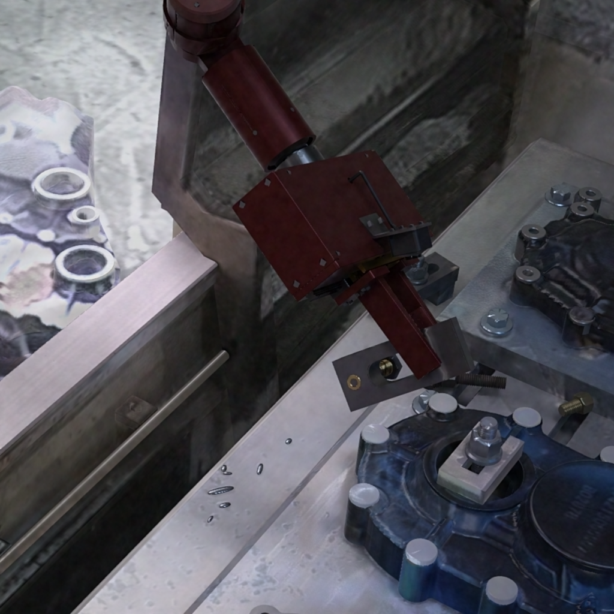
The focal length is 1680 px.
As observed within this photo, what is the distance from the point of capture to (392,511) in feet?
4.490

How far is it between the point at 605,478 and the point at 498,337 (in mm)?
272

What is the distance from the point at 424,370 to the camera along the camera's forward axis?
1205 millimetres

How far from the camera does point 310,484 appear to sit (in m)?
1.445

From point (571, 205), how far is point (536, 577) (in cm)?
53.6

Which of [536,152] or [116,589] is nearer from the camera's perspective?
[116,589]

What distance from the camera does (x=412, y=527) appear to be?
135.7 centimetres

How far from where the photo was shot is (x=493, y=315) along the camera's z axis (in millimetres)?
1622

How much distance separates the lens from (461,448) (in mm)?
1383

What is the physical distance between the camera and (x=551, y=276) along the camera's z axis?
1.651m

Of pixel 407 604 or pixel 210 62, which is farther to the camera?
pixel 407 604

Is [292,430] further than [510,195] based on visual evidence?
No

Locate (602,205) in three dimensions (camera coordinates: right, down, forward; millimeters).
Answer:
(318, -109, 1808)

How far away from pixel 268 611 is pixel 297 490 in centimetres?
18.7

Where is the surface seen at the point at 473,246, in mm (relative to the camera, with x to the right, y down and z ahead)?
(177, -64, 1783)

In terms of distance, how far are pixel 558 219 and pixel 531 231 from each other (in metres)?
0.050

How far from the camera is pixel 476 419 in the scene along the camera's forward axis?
146.5 cm
